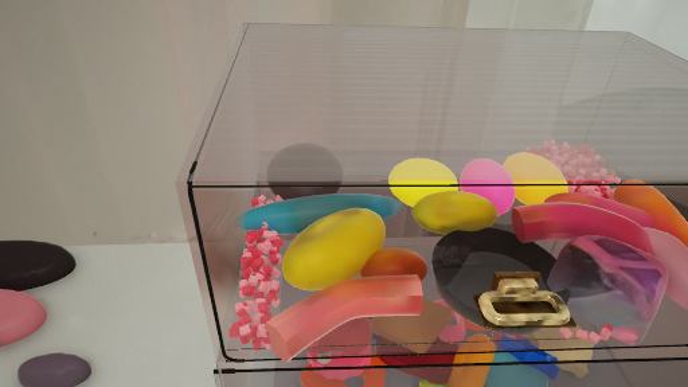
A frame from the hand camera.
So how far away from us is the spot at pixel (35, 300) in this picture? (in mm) 430
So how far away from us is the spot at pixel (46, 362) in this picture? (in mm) 374
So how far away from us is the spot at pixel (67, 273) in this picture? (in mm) 477
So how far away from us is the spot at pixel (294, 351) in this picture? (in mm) 242
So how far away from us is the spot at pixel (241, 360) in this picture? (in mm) 251
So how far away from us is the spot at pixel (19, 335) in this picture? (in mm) 409
